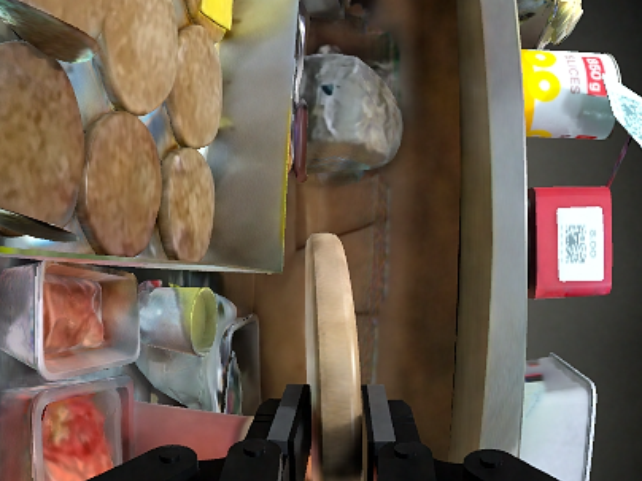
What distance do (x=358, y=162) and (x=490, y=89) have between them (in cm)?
27.7

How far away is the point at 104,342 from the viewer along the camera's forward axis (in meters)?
0.510

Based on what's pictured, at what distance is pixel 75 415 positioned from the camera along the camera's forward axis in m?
0.414

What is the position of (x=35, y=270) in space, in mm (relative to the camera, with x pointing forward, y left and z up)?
(368, 226, -28)

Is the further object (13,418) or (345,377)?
(13,418)

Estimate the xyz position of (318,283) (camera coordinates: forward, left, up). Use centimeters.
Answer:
(14.5, 0.1, -1.2)

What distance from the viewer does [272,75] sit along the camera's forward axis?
467 millimetres

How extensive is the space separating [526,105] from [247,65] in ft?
0.932

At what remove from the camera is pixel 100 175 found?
283mm

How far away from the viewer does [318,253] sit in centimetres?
15.5

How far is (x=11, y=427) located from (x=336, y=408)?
365 mm

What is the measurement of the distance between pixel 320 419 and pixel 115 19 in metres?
0.263

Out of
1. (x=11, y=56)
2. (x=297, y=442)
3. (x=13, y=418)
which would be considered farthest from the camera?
(x=13, y=418)

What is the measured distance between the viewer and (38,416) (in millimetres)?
352

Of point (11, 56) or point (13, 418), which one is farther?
point (13, 418)

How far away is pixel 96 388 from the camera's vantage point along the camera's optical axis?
43.3 centimetres

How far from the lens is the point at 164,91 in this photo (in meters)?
0.350
